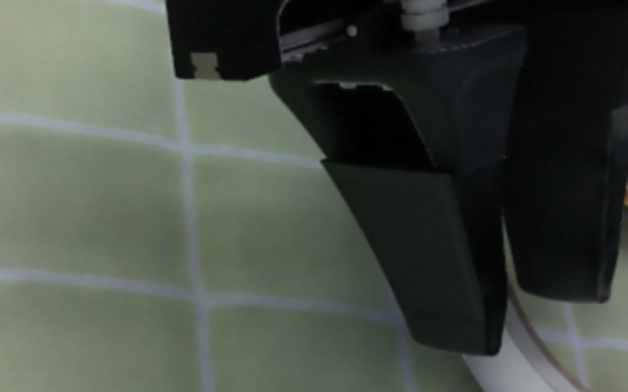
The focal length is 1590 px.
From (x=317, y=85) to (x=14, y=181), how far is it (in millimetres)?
69

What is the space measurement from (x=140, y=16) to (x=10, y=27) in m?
0.033

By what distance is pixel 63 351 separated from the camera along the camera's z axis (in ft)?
1.031

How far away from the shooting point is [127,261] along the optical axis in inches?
13.15

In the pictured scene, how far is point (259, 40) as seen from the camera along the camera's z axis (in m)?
0.274

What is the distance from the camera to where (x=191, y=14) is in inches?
10.99

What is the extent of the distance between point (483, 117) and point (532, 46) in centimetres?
5.0

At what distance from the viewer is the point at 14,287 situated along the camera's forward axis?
317 millimetres

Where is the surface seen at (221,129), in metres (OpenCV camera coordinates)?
(-0.021, -0.015, 0.365)

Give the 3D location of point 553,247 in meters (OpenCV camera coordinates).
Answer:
(0.052, 0.011, 0.349)

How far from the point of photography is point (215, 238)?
0.348 metres

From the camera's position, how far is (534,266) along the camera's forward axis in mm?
354

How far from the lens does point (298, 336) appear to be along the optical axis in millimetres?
341

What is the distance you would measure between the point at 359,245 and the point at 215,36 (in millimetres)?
100

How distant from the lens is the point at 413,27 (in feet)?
0.958

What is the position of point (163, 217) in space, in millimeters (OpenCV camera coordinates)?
(-33, 5, 344)
